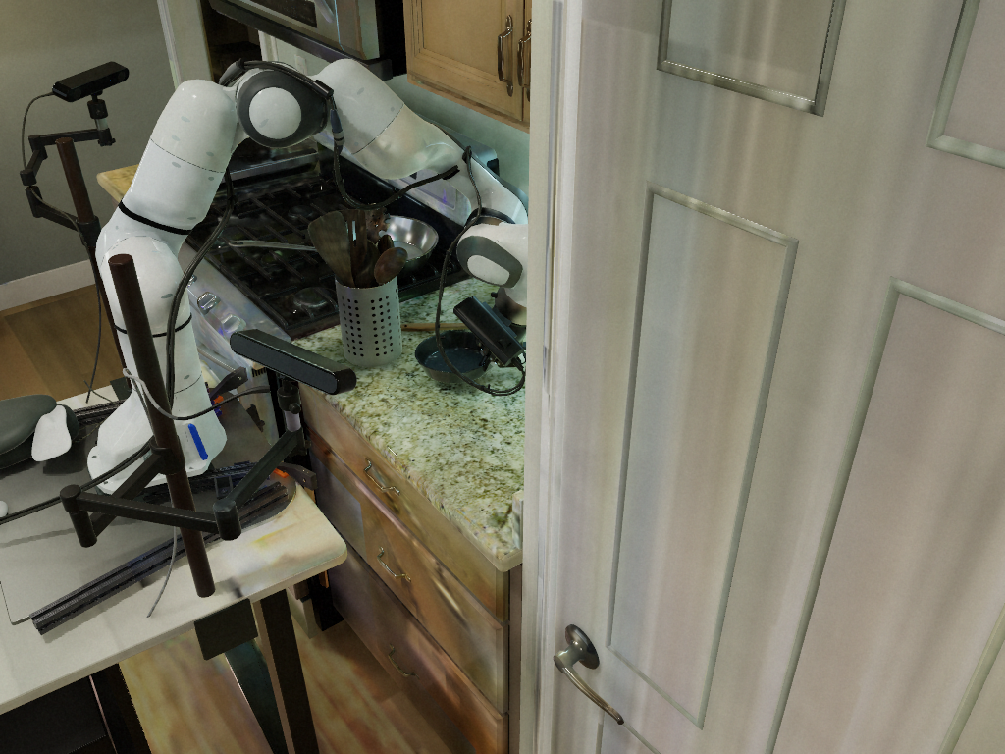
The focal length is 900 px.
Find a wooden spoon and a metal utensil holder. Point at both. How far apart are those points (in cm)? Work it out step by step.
Wooden spoon: at (388, 263), depth ≈ 166.9 cm
Metal utensil holder: at (392, 314), depth ≈ 174.8 cm
Gap in the image plane ≈ 8.9 cm
Depth gap = 174.8 − 166.9 = 7.9 cm
Total distance = √(gap in the image plane² + depth gap²) = √(8.9² + 7.9²) = 11.9 cm
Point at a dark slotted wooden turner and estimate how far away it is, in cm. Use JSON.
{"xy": [356, 214], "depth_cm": 169.6}
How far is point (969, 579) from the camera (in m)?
0.718
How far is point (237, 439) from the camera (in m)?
1.630
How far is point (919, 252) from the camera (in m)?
0.650
